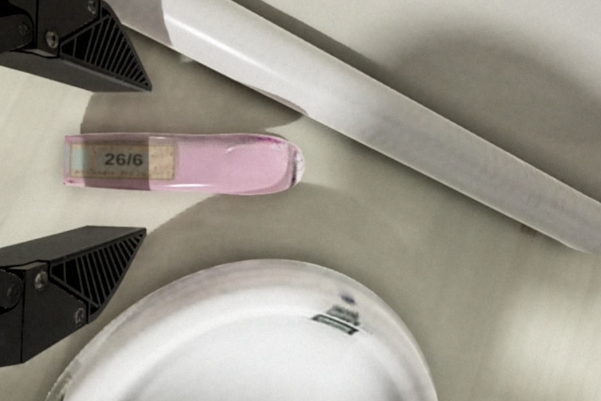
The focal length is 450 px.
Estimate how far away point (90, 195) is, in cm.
22.3
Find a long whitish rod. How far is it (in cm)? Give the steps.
Location: (241, 49)
Endpoints: (260, 91), (291, 34)
Size in pixels = sqrt((291 - 260)^2 + (91 - 34)^2) = 65 px
True size ≈ 3.3 cm
Distance = focal length * true size / size in pixels = 450 * 3.3 / 65 = 22.8 cm
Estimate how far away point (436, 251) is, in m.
0.285
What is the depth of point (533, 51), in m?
0.219
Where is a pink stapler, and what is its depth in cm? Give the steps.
Location: (224, 164)
Endpoints: (64, 157), (304, 166)
Size in pixels = sqrt((304 - 64)^2 + (166 - 157)^2) = 240 px
True size ≈ 10.6 cm
Distance = focal length * true size / size in pixels = 450 * 10.6 / 240 = 19.9 cm
